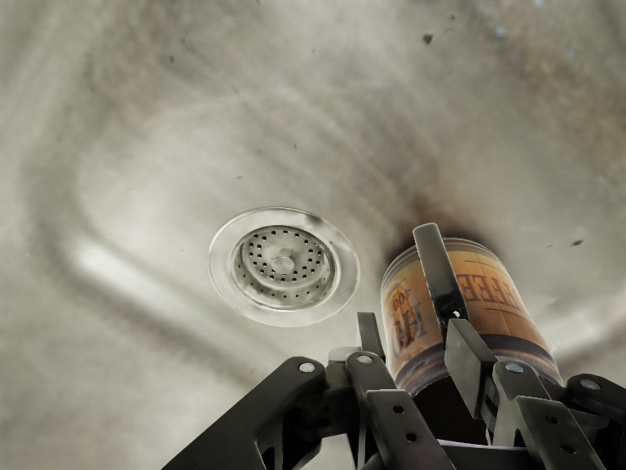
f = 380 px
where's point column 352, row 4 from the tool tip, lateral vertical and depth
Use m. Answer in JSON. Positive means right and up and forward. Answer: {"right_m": -0.025, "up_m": 0.150, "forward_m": 0.058}
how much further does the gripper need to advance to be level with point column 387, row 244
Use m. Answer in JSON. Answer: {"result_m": 0.118}
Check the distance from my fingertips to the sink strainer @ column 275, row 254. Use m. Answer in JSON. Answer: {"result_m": 0.176}
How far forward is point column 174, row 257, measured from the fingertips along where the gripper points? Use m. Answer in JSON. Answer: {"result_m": 0.124}
